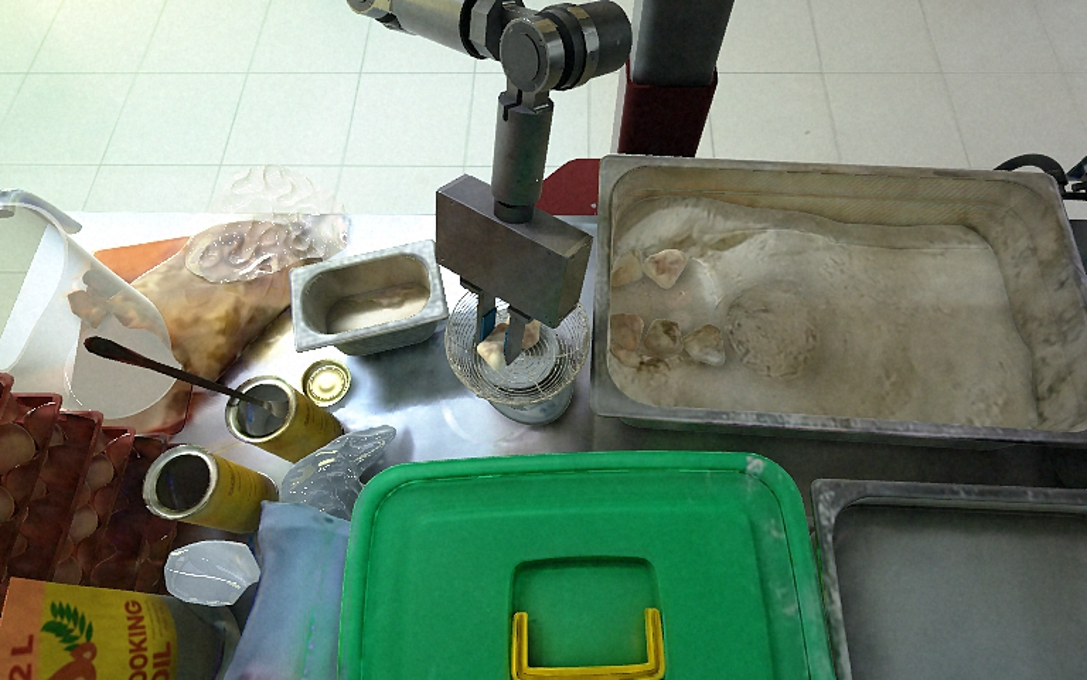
the small steel pan at (326, 295) width, estimated ... 4.9 inches
distance from camera to the small steel pan at (326, 295) ... 29.6 inches
length of the small steel pan at (326, 295) ... 7.0 inches
